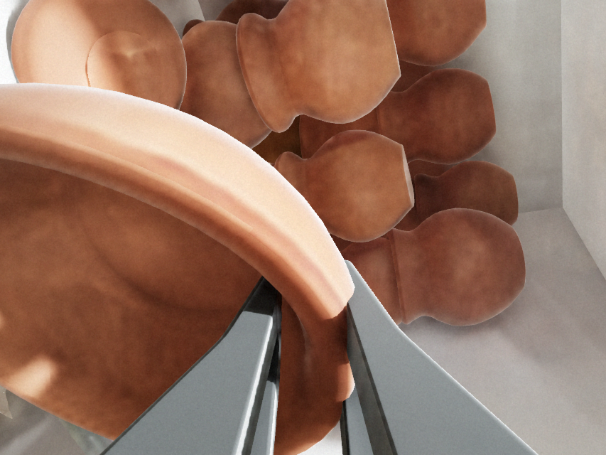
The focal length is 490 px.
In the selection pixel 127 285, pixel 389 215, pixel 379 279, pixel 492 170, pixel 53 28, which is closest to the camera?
pixel 127 285

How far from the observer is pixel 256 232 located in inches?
3.02

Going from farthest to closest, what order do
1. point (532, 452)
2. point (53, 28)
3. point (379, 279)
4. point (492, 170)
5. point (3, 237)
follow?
1. point (492, 170)
2. point (379, 279)
3. point (53, 28)
4. point (3, 237)
5. point (532, 452)

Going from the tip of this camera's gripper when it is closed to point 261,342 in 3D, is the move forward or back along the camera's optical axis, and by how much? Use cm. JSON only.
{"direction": "back", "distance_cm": 3.7}

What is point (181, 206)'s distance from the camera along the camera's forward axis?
7.6cm

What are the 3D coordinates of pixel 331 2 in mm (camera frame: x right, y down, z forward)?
(16, -129, 282)

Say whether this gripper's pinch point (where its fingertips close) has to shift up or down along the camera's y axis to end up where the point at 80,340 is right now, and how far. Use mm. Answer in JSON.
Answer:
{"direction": "down", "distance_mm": 20}

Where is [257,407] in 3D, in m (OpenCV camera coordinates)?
(-0.007, 0.027, 0.074)

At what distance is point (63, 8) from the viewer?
0.220 metres

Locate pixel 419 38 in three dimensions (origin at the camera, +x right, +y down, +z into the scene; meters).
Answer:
(0.084, -0.136, 0.353)

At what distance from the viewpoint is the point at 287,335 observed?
0.122m

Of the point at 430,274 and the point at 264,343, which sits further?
the point at 430,274

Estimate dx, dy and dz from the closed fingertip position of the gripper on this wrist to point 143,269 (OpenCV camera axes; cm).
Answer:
(-4.8, -0.1, 2.6)

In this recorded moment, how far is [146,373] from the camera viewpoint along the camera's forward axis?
14.6 centimetres

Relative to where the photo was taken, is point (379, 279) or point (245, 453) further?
point (379, 279)

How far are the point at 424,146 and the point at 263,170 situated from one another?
337 millimetres

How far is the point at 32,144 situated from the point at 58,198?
0.191 ft

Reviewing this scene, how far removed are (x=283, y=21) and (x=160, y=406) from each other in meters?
0.276

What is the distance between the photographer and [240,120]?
31.6cm

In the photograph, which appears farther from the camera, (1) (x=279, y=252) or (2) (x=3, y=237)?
(2) (x=3, y=237)

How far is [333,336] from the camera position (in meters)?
0.088

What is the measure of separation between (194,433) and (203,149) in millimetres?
42

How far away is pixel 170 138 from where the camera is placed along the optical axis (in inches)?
3.06

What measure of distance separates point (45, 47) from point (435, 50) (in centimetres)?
25.7

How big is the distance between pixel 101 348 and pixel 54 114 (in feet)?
0.295

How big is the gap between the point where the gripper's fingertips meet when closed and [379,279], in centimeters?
26.1

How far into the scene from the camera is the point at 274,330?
95 millimetres
